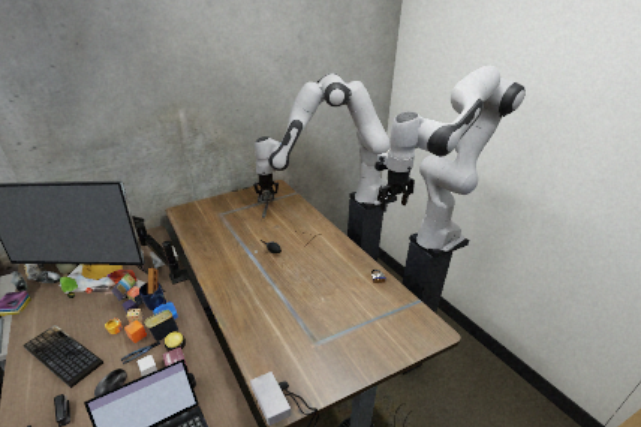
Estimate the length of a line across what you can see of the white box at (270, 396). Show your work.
True size ≈ 14.5 cm
Endpoints: (260, 376), (281, 420)
Apparent size = √((281 − 260)² + (420 − 376)²) = 49 px
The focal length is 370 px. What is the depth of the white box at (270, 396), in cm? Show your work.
Distance = focal length × true size / apparent size = 370 × 14.5 / 49 = 109.5 cm
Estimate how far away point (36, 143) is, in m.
1.70
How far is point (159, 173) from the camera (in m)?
2.01
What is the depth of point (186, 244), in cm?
182.1
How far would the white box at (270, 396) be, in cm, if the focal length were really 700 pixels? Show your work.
Distance = focal length × true size / apparent size = 700 × 14.5 / 49 = 207.1 cm
